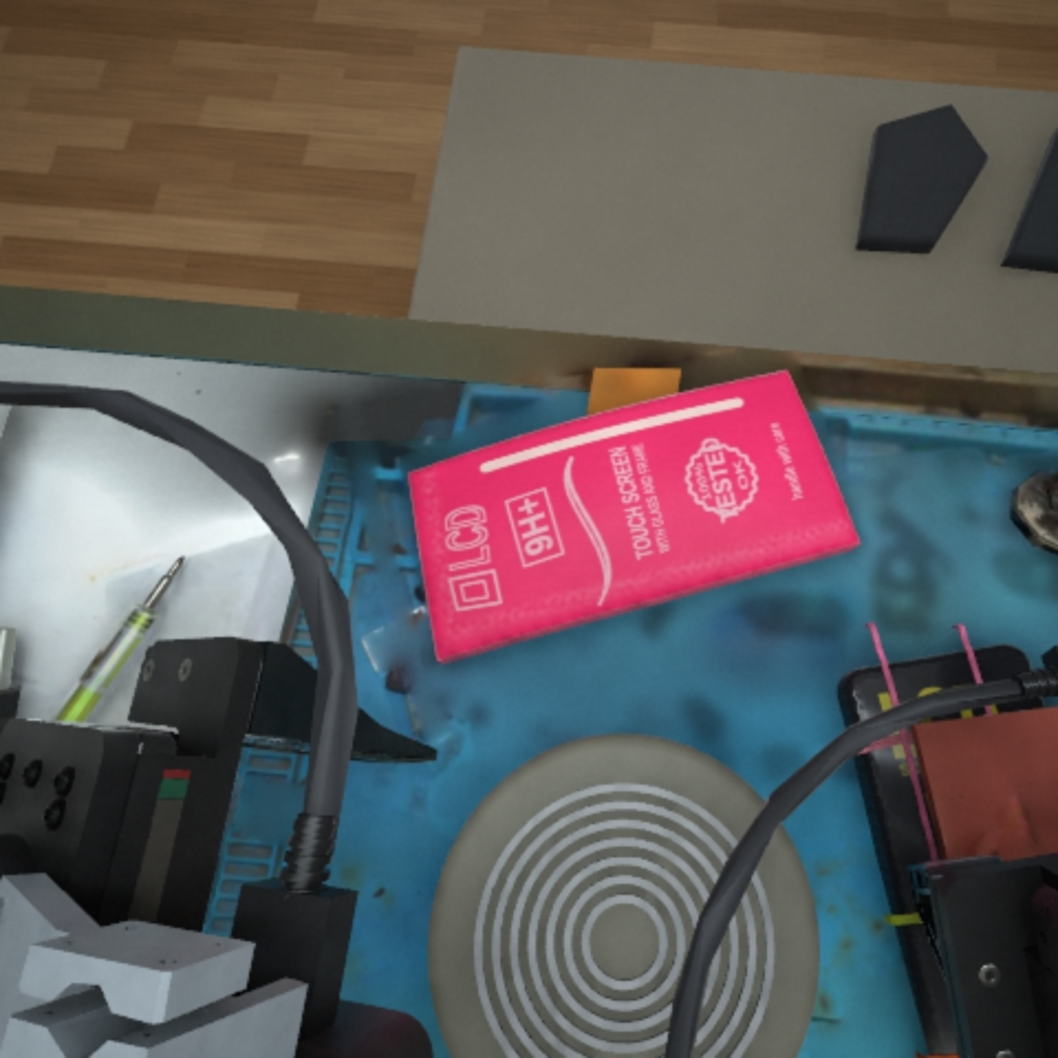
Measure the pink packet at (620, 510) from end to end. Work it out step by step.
Real size ≈ 17.7 cm
Opposite edges: (421, 566), (824, 454)
Apparent size = sqrt((824 - 421)^2 + (566 - 454)^2) = 418 px
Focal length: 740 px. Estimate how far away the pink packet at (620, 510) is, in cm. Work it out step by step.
Distance from the camera = focal length * real size / apparent size = 740 * 17.7 / 418 = 31.3 cm
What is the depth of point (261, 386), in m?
0.344
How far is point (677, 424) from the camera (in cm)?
31.8
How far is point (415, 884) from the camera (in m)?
0.285
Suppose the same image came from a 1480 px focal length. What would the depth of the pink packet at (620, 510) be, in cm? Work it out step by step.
Distance from the camera = focal length * real size / apparent size = 1480 * 17.7 / 418 = 62.7 cm
